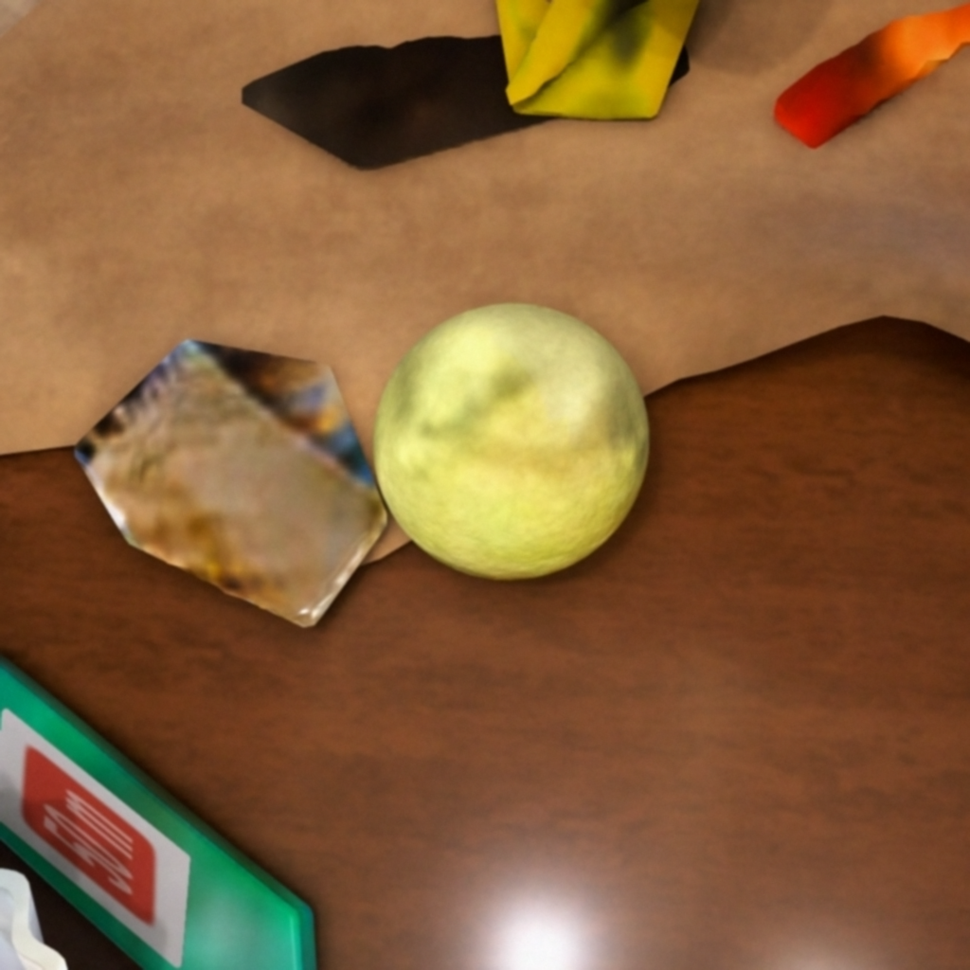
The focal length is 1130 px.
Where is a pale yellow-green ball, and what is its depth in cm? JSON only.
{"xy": [484, 483], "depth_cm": 24.0}
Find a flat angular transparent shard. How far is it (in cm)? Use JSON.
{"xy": [229, 485], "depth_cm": 29.5}
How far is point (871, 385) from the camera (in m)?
0.29
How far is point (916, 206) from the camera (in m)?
0.29
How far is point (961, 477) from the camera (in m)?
0.28
